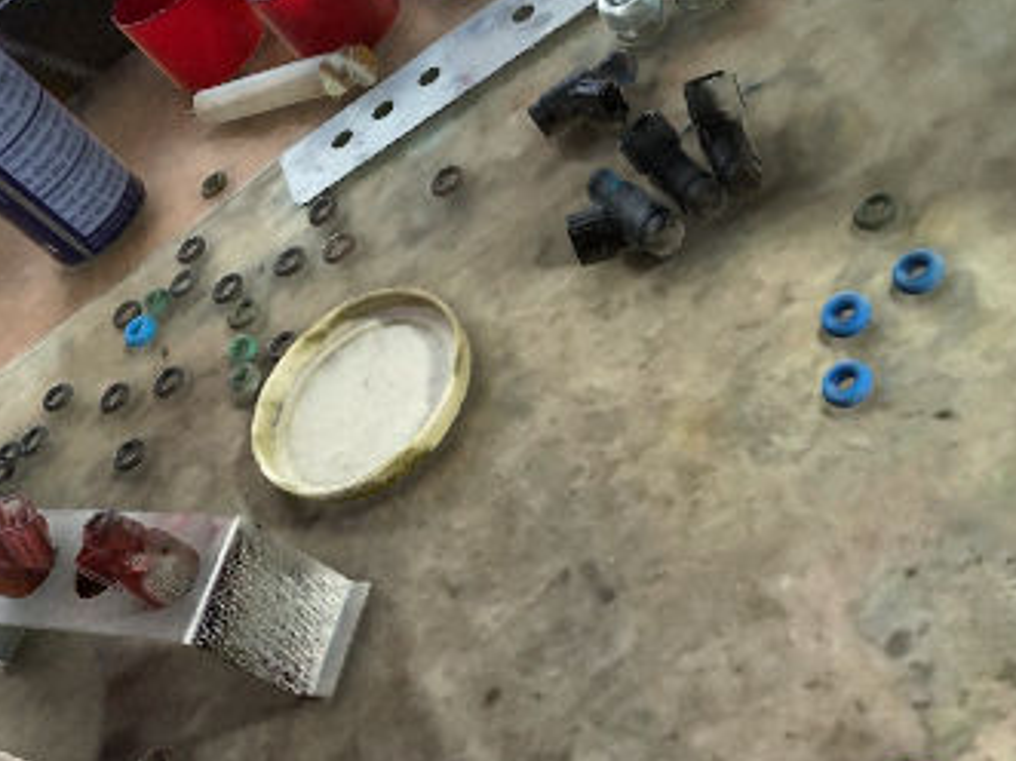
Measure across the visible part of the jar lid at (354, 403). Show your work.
Actual size ≈ 8.2 cm
Opposite edges: (274, 484), (449, 309)
Size in pixels = √((449 - 274)² + (484 - 309)²) = 247 px
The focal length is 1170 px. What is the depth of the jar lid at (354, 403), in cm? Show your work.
Depth = focal length × actual size / size in pixels = 1170 × 8.2 / 247 = 38.8 cm
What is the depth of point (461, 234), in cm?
42.0
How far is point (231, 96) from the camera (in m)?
0.514
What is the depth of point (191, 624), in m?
0.313
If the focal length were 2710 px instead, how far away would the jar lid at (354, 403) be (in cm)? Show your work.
Depth = focal length × actual size / size in pixels = 2710 × 8.2 / 247 = 90.0 cm
